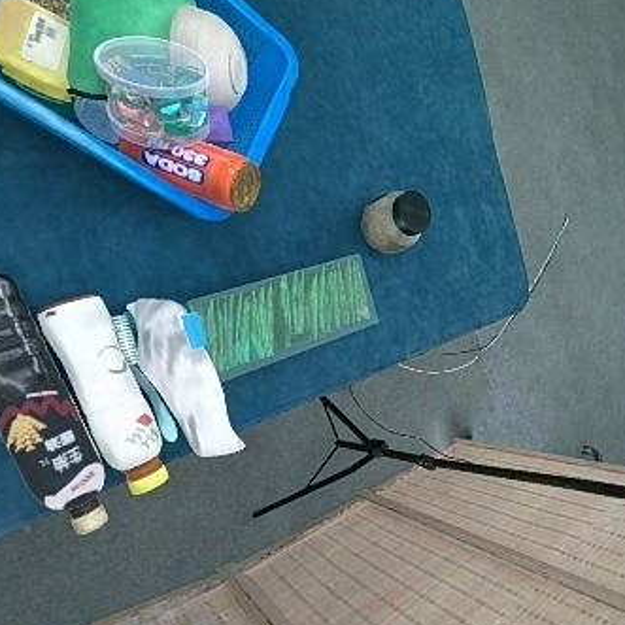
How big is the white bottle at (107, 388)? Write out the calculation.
Physical size ≈ 20.6 cm
Opposite edges: (65, 300), (149, 474)
Size in the image = √((149 − 65)² + (474 − 300)²) = 193 px
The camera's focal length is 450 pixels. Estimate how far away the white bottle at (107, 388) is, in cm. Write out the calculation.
Depth = focal length × physical size ÷ size in the image = 450 × 20.6 ÷ 193 = 48.0 cm
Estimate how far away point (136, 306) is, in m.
0.52
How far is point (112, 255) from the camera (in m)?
0.54
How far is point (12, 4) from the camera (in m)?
0.43
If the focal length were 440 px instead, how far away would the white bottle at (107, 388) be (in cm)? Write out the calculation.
Depth = focal length × physical size ÷ size in the image = 440 × 20.6 ÷ 193 = 47.0 cm
